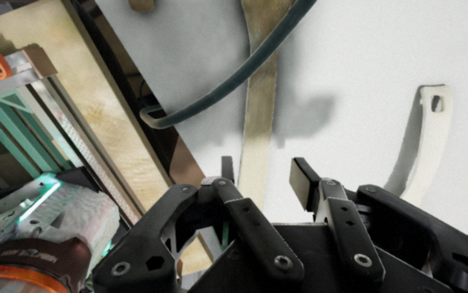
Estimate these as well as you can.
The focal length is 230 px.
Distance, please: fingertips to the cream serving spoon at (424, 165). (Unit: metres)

0.146 meters

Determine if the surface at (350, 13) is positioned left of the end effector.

nope

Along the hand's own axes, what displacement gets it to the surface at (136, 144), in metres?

left 0.180 meters, then down 0.069 meters, then forward 0.245 meters

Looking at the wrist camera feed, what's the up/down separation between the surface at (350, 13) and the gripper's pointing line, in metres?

up 0.103 meters

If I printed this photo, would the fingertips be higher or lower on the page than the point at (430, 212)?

higher

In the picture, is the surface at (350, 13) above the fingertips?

yep

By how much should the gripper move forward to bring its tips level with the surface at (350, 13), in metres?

0.026 meters

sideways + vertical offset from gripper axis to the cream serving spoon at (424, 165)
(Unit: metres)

right 0.144 meters, then down 0.011 meters

